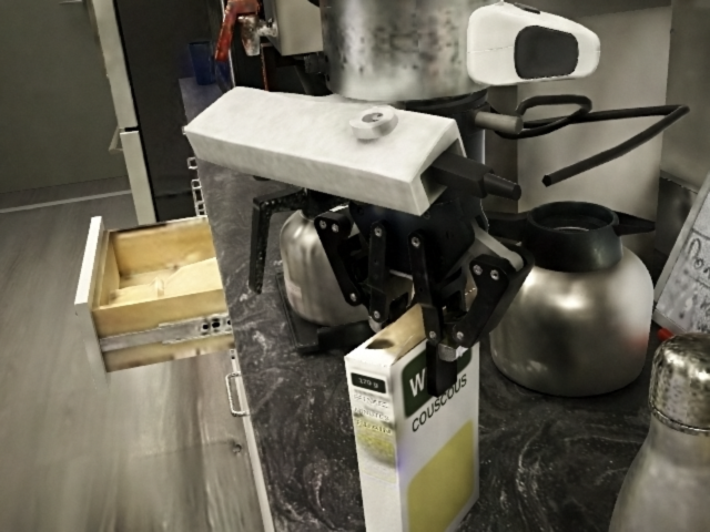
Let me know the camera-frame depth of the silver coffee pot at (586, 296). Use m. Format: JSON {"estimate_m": 0.717}
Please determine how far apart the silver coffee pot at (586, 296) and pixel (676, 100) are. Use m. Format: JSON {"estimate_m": 0.420}
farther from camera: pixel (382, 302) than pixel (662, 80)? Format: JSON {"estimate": false}
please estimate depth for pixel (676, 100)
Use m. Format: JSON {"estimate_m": 0.992}
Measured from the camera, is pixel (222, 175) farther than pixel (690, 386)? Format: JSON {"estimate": true}
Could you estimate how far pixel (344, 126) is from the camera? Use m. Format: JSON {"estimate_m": 0.312}
